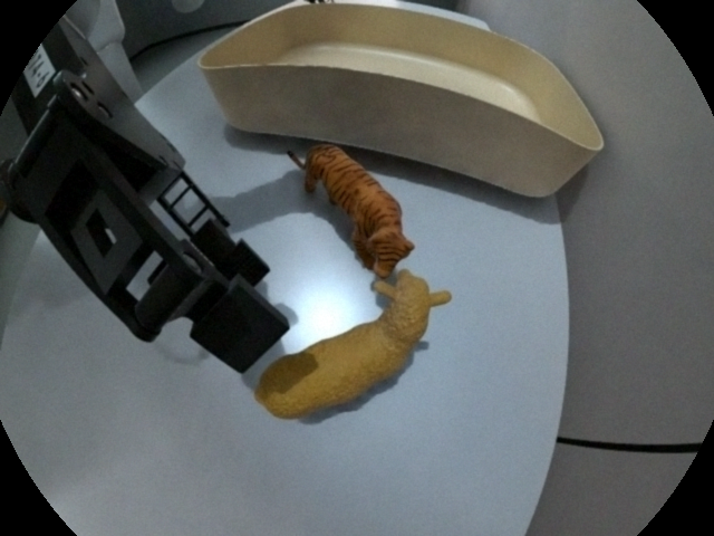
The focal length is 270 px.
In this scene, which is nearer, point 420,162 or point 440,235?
point 440,235

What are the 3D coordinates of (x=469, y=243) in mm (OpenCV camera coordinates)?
(79, -17, 177)

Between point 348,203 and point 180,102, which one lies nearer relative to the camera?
point 348,203

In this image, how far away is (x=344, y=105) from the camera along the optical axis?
0.518ft

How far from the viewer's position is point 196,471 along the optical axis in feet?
0.358

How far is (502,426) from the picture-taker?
0.127m

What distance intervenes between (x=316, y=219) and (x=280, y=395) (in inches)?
4.82

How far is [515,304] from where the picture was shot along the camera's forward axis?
0.524 ft

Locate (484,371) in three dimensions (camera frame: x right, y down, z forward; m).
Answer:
(0.078, 0.063, 0.142)

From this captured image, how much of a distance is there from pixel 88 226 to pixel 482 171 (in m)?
0.215

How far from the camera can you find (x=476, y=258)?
0.566 feet

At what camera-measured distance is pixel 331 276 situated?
0.164m

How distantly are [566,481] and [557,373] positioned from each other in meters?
0.080

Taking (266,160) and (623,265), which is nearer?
(623,265)

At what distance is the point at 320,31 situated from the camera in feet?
0.903

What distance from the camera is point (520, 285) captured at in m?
0.165

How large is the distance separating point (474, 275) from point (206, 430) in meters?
0.198
